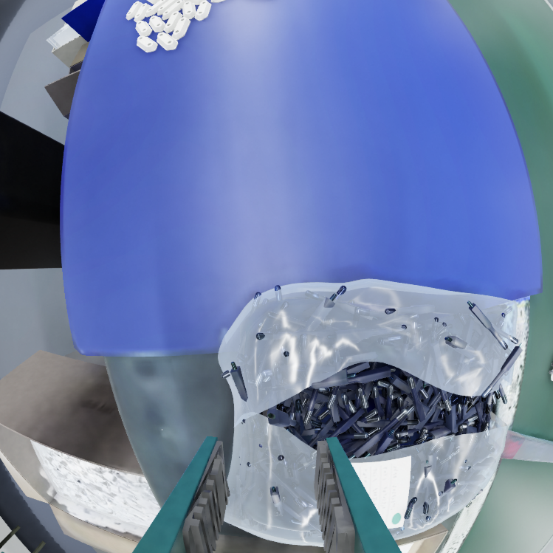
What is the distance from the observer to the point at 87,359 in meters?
0.686

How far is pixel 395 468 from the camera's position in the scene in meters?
0.126

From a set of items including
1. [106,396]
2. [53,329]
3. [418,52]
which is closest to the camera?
[418,52]

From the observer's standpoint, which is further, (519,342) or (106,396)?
(106,396)

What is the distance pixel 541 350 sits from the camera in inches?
6.88

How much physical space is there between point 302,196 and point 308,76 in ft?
0.333

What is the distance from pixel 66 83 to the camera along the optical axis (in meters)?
0.406

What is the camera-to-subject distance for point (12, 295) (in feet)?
3.110

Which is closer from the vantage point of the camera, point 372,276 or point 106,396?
point 372,276

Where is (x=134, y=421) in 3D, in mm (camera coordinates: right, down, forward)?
(-120, 122, 184)

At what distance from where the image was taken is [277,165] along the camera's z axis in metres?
0.170

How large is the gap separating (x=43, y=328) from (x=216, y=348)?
1351mm

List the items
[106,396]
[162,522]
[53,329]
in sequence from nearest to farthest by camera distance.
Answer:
[162,522], [106,396], [53,329]

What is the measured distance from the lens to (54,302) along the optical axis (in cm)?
94.3

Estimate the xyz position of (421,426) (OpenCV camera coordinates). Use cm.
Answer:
(10.1, 10.4, 14.9)

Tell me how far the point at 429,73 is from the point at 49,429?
0.719 meters

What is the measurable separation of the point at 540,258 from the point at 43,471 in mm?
1115

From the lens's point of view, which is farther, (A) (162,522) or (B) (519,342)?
(B) (519,342)

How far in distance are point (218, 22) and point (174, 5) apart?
0.206 feet

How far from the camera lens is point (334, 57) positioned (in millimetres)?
165

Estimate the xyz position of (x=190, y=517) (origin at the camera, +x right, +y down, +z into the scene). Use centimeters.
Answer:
(-2.0, 5.7, 4.4)

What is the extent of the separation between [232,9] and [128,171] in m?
0.187

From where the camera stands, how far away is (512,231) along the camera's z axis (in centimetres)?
16.2
